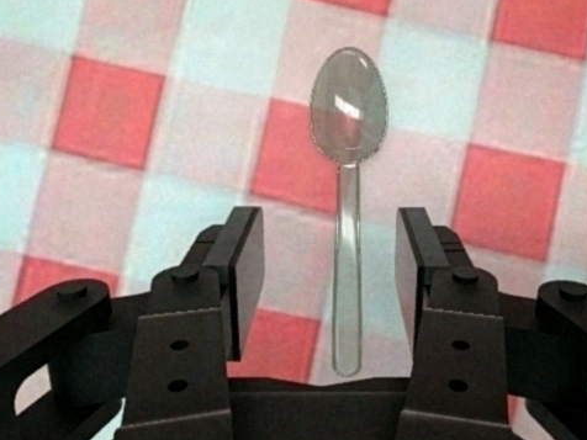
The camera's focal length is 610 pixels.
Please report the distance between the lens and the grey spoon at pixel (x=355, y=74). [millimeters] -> 233 millimeters
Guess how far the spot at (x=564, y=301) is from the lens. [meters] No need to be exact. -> 0.10 meters
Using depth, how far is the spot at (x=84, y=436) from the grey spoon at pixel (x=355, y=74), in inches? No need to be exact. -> 6 inches
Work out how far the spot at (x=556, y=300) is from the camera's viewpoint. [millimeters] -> 103 millimeters
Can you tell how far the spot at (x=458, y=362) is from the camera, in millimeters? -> 79 millimeters
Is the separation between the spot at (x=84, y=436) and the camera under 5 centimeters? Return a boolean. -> False
